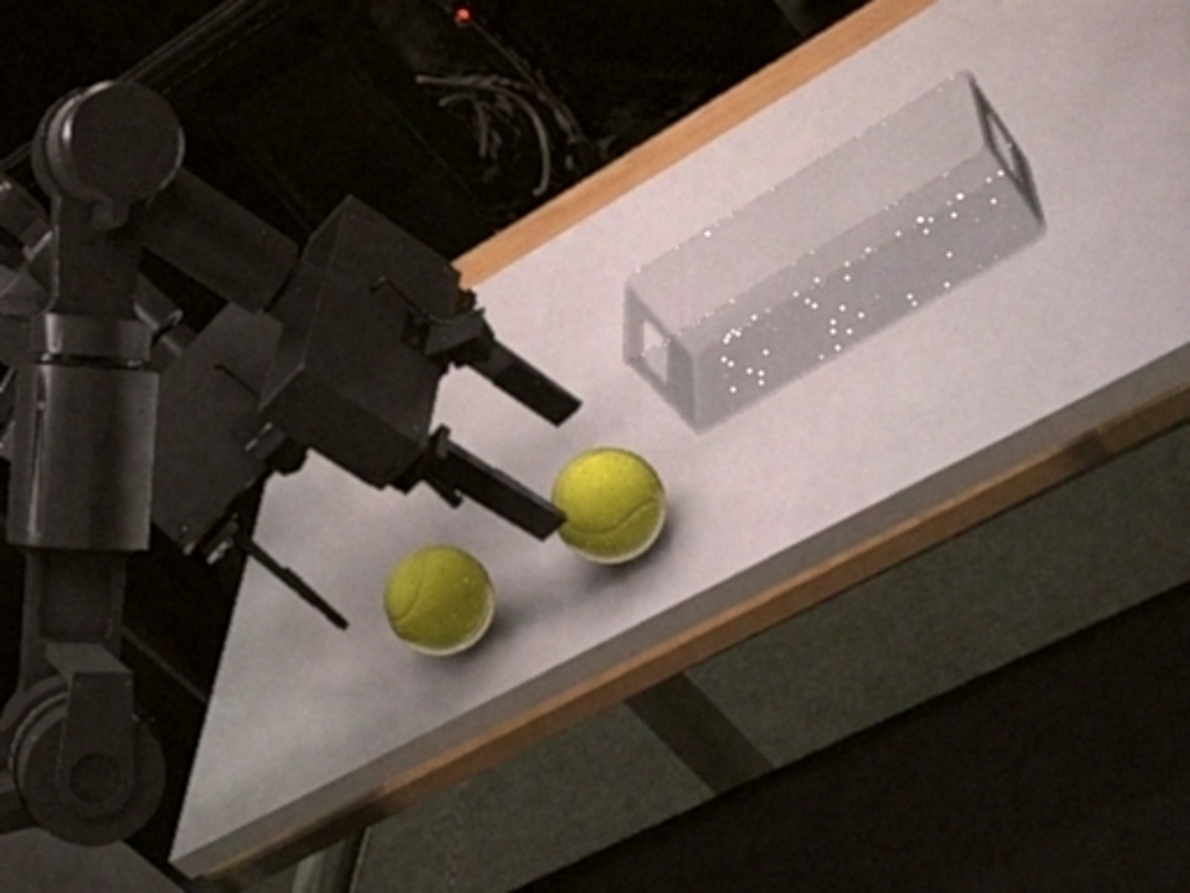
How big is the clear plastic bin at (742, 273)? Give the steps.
Physical size ≈ 26.8 cm
Edge pixels: (642, 376), (1017, 145)
Size in pixels = √((1017 − 642)² + (376 − 145)²) = 440 px
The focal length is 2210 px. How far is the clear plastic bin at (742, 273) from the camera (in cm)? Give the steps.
Distance = focal length × physical size ÷ size in pixels = 2210 × 26.8 ÷ 440 = 134.6 cm
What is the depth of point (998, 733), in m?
1.292
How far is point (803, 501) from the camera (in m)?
1.246
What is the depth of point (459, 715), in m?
1.320
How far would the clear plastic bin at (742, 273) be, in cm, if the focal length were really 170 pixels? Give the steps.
Distance = focal length × physical size ÷ size in pixels = 170 × 26.8 ÷ 440 = 10.4 cm
